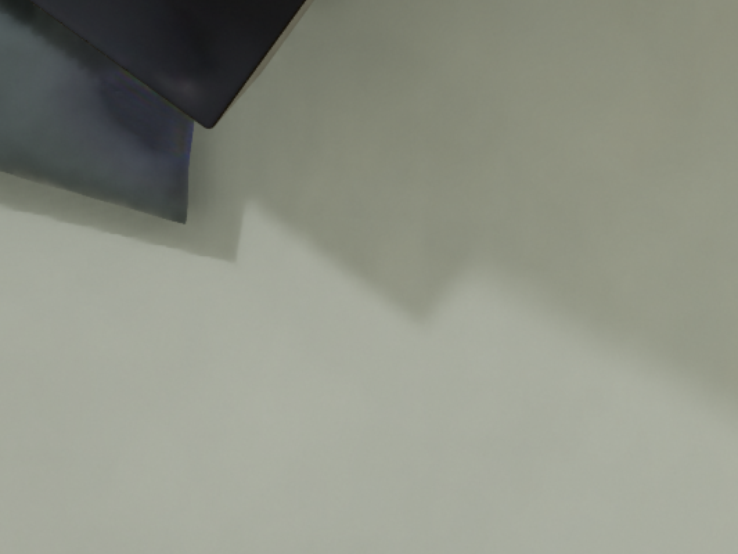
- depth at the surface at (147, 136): 494 mm.
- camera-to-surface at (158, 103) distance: 490 mm.
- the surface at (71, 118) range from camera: 483 mm.
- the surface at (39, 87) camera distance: 478 mm.
